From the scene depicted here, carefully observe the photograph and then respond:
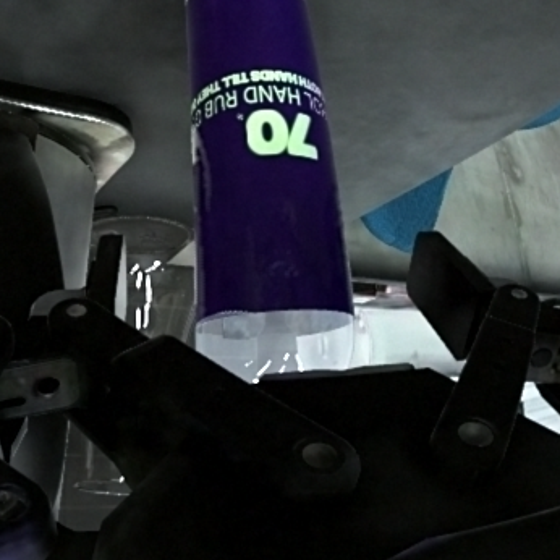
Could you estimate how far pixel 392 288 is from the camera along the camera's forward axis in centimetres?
86.8

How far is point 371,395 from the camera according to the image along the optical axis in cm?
9.6

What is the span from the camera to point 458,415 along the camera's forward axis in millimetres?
83

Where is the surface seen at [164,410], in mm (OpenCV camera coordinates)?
(-17, 20, 83)

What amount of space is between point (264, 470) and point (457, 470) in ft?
0.09

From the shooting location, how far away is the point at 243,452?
0.243 ft

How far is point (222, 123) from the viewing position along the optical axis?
162 mm

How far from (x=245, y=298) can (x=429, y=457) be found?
0.250ft

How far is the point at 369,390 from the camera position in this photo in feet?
0.32

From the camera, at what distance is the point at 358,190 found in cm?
41.1

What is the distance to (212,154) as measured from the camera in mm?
162

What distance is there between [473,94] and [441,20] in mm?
75

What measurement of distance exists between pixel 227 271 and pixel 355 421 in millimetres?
71

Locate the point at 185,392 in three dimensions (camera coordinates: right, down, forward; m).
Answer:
(-0.014, 0.017, 0.081)
